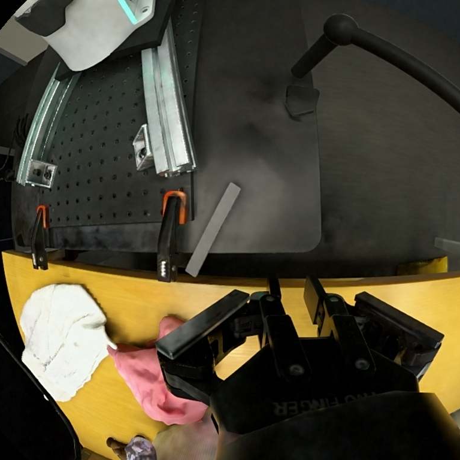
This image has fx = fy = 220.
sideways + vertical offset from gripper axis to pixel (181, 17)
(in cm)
14.9 left and 36.3 up
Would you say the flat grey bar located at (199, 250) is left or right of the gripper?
left
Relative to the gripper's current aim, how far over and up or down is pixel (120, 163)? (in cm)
21.0 left and 10.8 up
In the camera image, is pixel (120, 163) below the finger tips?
no
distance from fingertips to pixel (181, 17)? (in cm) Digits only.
42.0
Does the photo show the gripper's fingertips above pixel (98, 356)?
yes
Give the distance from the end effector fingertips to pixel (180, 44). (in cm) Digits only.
35.3
